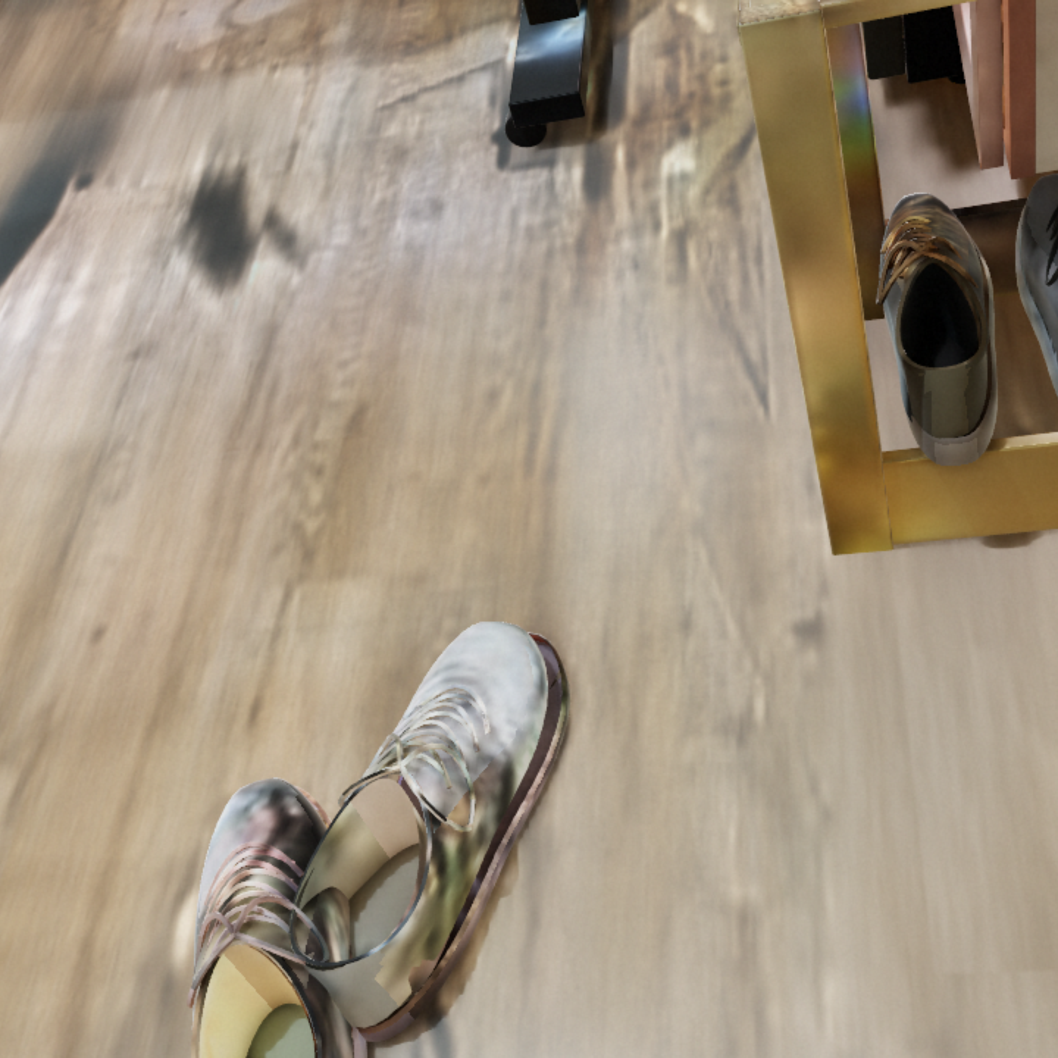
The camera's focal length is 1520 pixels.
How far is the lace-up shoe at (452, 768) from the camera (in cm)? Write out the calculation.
Physical span ≈ 30.5 cm
Opposite edges: (338, 1008), (520, 627)
Span in the image = √((520 − 338)² + (1008 − 627)²) = 422 px
Depth = focal length × physical span ÷ span in the image = 1520 × 30.5 ÷ 422 = 109.9 cm
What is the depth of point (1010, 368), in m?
1.22
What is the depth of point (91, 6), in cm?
209.9
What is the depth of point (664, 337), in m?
1.35
